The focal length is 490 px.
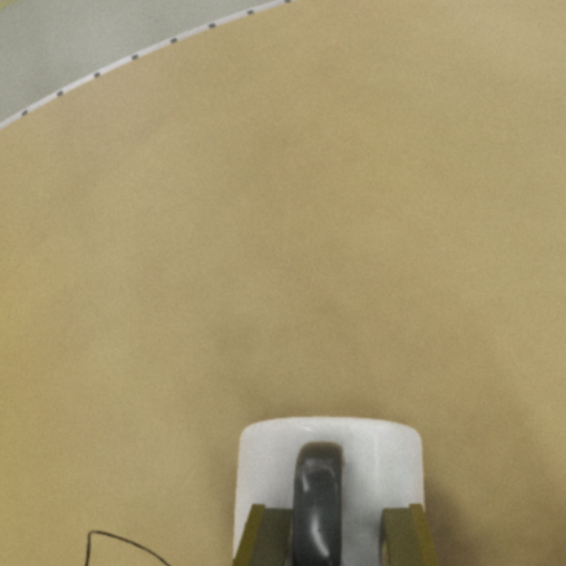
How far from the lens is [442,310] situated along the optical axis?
0.958 ft

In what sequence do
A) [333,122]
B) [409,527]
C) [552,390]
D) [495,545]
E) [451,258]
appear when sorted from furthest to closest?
[333,122] > [451,258] > [552,390] > [495,545] > [409,527]

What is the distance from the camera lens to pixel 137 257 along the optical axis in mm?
328

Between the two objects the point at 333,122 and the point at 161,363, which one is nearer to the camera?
the point at 161,363

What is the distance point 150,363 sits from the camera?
0.298 m

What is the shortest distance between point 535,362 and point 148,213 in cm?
28.1

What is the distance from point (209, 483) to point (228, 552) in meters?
0.042

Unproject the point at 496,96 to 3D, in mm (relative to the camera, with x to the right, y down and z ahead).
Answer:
(173, -157, 357)

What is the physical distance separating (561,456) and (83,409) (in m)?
0.300

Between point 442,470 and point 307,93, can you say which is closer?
point 442,470

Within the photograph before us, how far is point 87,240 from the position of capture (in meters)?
0.338

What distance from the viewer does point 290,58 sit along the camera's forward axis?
39.0cm

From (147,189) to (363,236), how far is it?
162 mm

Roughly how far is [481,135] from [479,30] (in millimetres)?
139

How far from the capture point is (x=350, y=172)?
33.7 centimetres

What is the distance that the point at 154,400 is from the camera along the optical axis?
288 millimetres

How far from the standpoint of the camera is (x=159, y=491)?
26.6cm

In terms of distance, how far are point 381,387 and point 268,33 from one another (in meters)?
0.326

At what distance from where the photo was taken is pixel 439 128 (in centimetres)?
34.7

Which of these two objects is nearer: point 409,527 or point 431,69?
point 409,527

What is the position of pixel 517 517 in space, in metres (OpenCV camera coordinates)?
(0.134, 0.137, 0.238)

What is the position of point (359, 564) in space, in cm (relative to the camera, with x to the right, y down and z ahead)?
(2.7, 10.8, 16.4)

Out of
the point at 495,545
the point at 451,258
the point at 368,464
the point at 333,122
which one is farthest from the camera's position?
the point at 333,122
